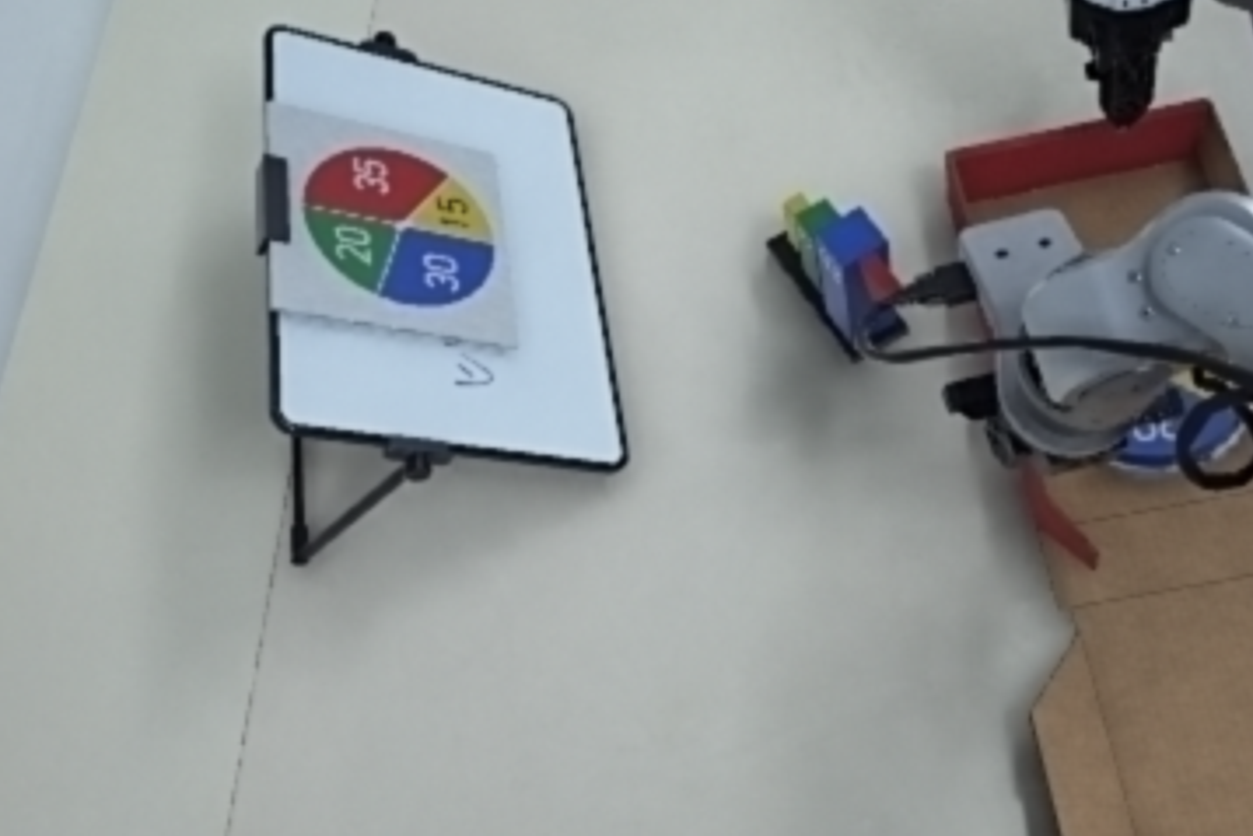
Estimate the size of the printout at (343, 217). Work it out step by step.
Actual size ≈ 14.9 cm
Edges: (255, 203), (506, 245)
Size in the image = √((506 - 255)² + (245 - 203)²) = 254 px
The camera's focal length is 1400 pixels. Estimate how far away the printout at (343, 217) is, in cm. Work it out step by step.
Depth = focal length · actual size / size in the image = 1400 · 14.9 / 254 = 82.1 cm
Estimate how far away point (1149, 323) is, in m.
0.504
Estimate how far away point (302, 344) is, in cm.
74.5
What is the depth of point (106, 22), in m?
1.091
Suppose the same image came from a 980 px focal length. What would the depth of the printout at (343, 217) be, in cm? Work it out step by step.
Depth = focal length · actual size / size in the image = 980 · 14.9 / 254 = 57.5 cm
